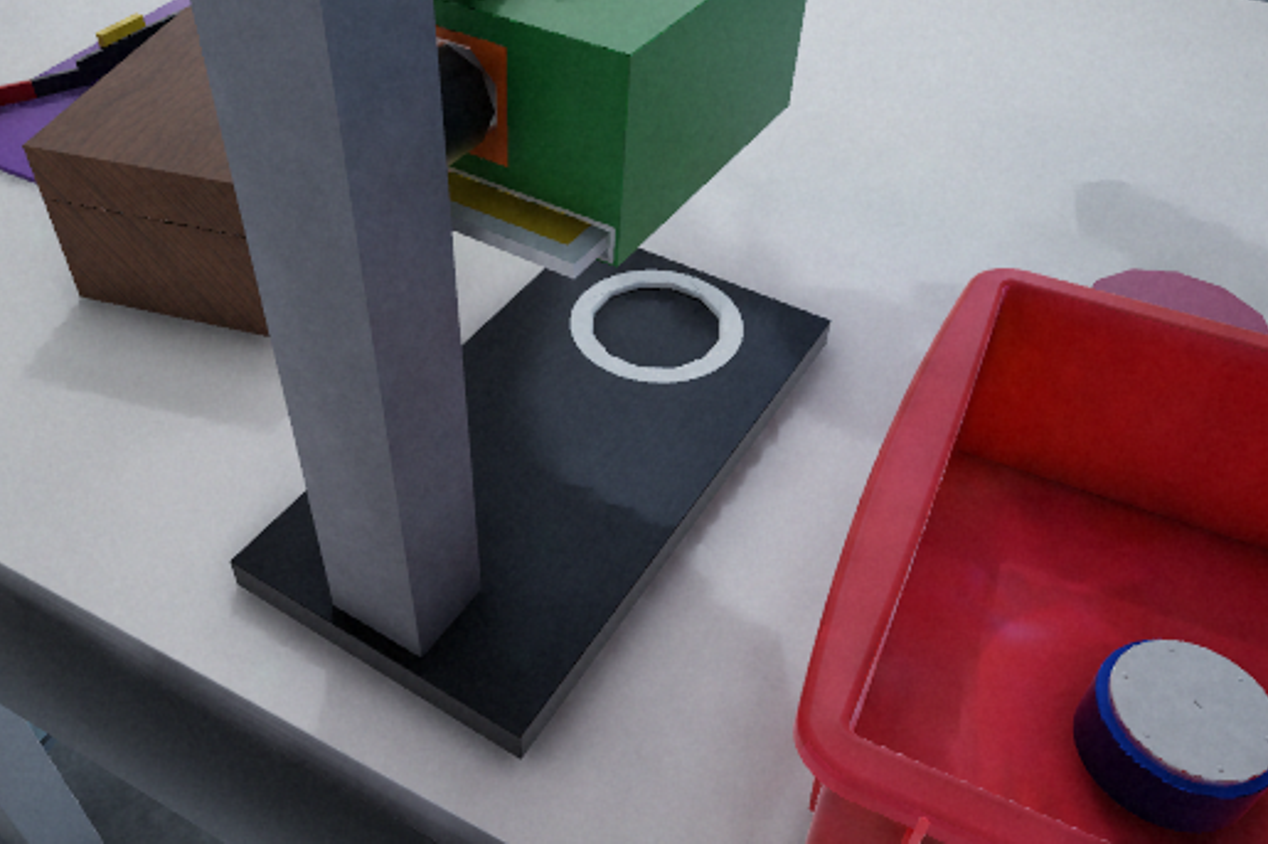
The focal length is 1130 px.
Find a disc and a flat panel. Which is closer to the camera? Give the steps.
Disc: pixel (1155, 707), depth: about 27.9 cm
Flat panel: pixel (530, 237), depth: about 24.6 cm
Comparison: 24.6 < 27.9
Answer: flat panel
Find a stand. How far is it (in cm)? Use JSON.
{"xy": [461, 481], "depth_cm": 28.8}
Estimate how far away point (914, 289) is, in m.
0.44
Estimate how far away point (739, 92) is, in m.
0.27
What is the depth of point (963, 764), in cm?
29.4
